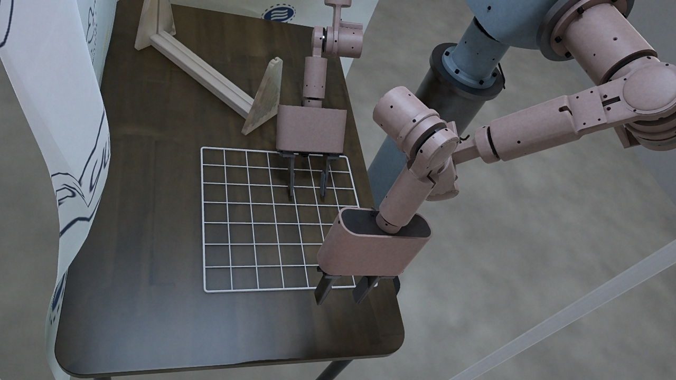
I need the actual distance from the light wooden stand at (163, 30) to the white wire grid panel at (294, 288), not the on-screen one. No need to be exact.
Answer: 76 cm
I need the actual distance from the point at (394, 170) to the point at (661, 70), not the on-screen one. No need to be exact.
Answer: 72 cm
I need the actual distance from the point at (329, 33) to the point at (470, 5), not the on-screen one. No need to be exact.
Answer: 29 cm
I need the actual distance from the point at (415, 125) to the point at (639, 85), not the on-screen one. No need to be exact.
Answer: 36 cm
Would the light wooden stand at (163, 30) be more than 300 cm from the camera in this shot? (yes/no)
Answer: no
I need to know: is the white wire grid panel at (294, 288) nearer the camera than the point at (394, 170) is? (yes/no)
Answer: yes
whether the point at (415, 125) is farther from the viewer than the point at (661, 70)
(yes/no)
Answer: no
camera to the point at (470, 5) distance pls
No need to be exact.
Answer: 99 cm
